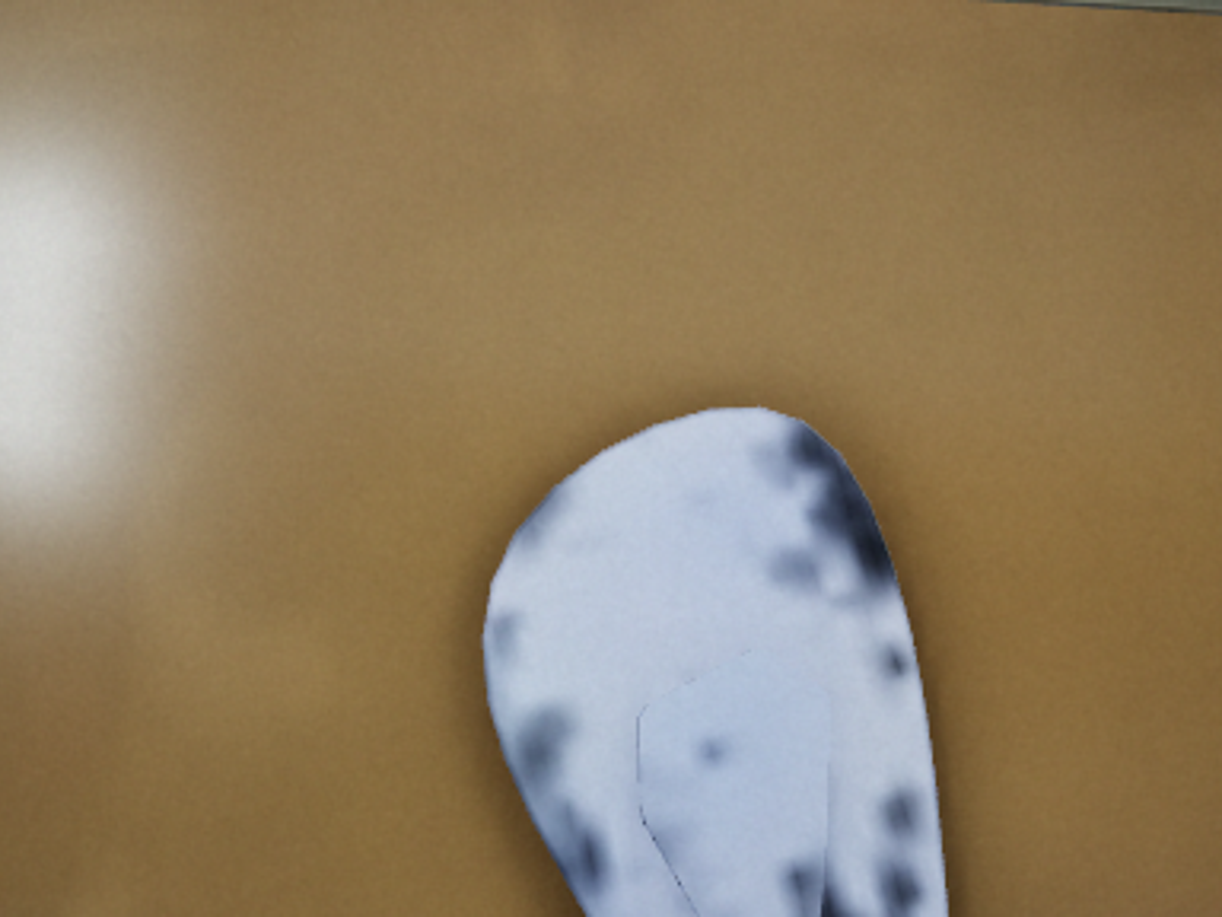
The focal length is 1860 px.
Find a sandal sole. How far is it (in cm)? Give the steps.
Location: (727, 714)
Opposite edges: (487, 700), (916, 653)
Size in pixels = sqrt((916 - 487)^2 + (700 - 653)^2) = 432 px
Real size: about 4.8 cm
Depth = focal length * real size / size in pixels = 1860 * 4.8 / 432 = 20.7 cm
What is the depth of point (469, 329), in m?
0.222
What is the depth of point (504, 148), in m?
0.227
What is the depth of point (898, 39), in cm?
23.0
